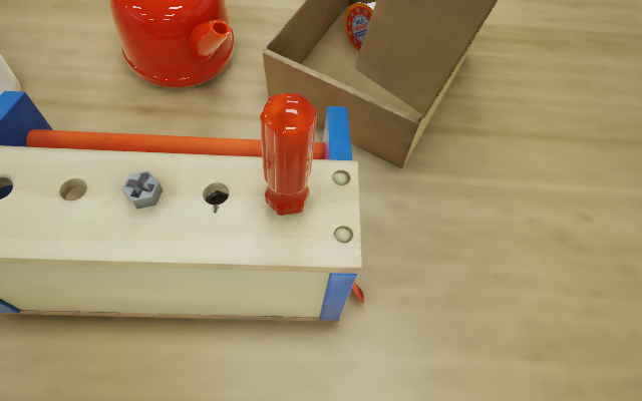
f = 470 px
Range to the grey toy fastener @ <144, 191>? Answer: The depth is 25.7 cm.
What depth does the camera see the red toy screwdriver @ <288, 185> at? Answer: It's 23.9 cm away.
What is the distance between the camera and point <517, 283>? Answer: 38.5 cm.
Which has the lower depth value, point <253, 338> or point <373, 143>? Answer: Point <253, 338>.
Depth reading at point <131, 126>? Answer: 43.4 cm.
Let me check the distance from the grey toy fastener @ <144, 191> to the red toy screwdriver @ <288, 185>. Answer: Roughly 8.2 cm.
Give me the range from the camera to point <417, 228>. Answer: Approximately 40.4 cm.
